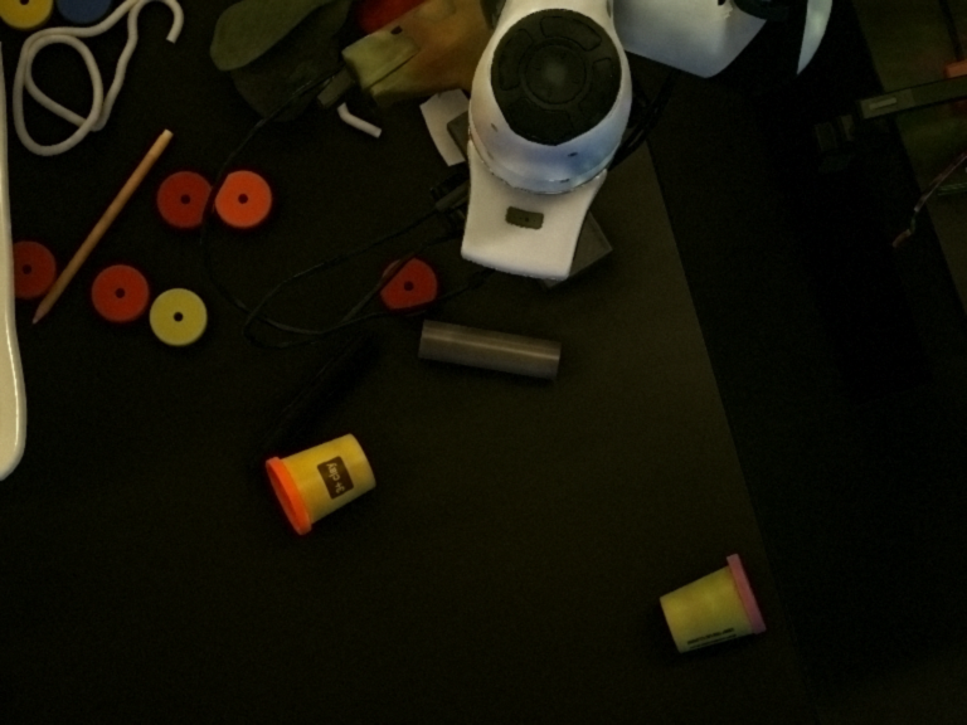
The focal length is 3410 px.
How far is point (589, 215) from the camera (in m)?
2.168
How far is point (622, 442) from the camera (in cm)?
218.6
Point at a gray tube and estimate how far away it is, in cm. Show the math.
Position in the image: (491, 350)
Opposite edges: (420, 338), (559, 361)
Span in the image = √((559 - 420)² + (361 - 338)²) = 141 px
Actual span ≈ 8.9 cm
Distance from the camera = focal length · actual span / span in the image = 3410 · 8.9 / 141 = 215.2 cm
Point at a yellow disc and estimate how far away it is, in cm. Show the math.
Position in the image: (193, 306)
Opposite edges: (178, 288), (178, 347)
Span in the image = 347 - 288 = 59 px
Actual span ≈ 3.7 cm
Distance from the camera = focal length · actual span / span in the image = 3410 · 3.7 / 59 = 213.8 cm
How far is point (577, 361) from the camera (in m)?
2.190
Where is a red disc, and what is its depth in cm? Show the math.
Position in the image: (168, 200)
Opposite edges: (173, 227), (190, 171)
Span in the image = √((190 - 173)² + (227 - 171)²) = 59 px
Actual span ≈ 3.8 cm
Distance from the camera = focal length · actual span / span in the image = 3410 · 3.8 / 59 = 219.6 cm
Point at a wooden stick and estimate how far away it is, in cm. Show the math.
Position in the image: (54, 290)
Opposite edges: (30, 327), (169, 131)
Span in the image = √((169 - 30)² + (327 - 131)²) = 240 px
Actual span ≈ 15.4 cm
Distance from the camera = focal length · actual span / span in the image = 3410 · 15.4 / 240 = 218.8 cm
